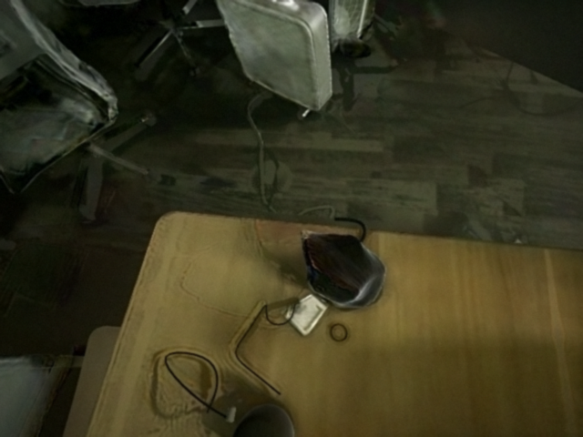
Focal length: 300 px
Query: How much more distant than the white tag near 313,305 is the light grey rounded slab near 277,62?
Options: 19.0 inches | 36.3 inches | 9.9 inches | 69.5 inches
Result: 36.3 inches
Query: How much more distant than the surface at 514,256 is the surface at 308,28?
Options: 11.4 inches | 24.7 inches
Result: 24.7 inches
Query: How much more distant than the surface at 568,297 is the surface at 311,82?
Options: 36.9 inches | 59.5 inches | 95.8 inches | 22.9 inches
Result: 36.9 inches
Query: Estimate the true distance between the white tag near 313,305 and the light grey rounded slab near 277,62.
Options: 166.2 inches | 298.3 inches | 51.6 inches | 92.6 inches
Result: 51.6 inches
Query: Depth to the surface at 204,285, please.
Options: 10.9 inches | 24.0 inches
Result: 24.0 inches
